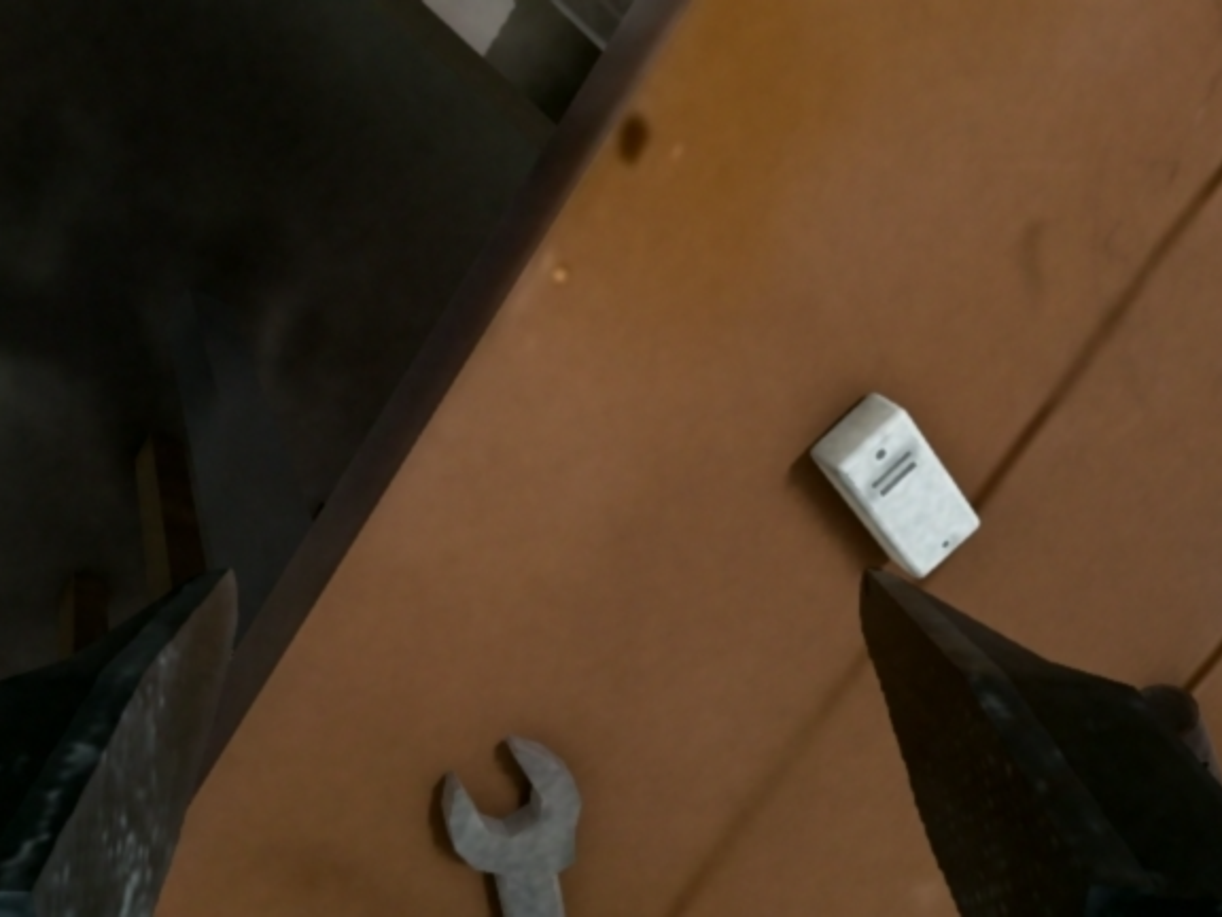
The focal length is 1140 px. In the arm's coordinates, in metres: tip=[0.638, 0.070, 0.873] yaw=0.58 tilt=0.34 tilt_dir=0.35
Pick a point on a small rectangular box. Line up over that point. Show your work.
Small rectangular box: at (900, 457)
Going straight down, the gripper lands at: (154, 14)
Offset right in the picture ≈ 0.123 m
Offset up in the picture ≈ -0.044 m
Picture right, in the arm's axes = (cos(yaw), sin(yaw)) = (cos(0.58), sin(0.58)) = (0.836, 0.548)
Picture up, in the arm's axes = (-sin(yaw), cos(yaw)) = (-0.548, 0.836)
Move = offset right × picture right + offset up × picture up = 0.123 × (0.836, 0.548) + (-0.044) × (-0.548, 0.836) = (0.127, 0.031) m
Goal = tip + move = (0.638, 0.070) + (0.127, 0.031) = (0.765, 0.101) m
Distance to move = √(0.127² + 0.031²) = 0.131 m
Lined up before the move (within 0.02 m)? 0.131 ≥ 0.02, so no
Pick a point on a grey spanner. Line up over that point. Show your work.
Grey spanner: at (548, 835)
Going straight down, the gripper lands at: (154, 14)
Offset right in the picture ≈ 0.039 m
Offset up in the picture ≈ -0.140 m
Picture right, in the arm's axes = (cos(yaw), sin(yaw)) = (cos(0.58), sin(0.58)) = (0.836, 0.548)
Picture up, in the arm's axes = (-sin(yaw), cos(yaw)) = (-0.548, 0.836)
Move = offset right × picture right + offset up × picture up = 0.039 × (0.836, 0.548) + (-0.140) × (-0.548, 0.836) = (0.109, -0.096) m
Goal = tip + move = (0.638, 0.070) + (0.109, -0.096) = (0.747, -0.026) m
Distance to move = √(0.109² + (-0.096)²) = 0.145 m
Lined up before the move (within 0.02 m)? 0.145 ≥ 0.02, so no
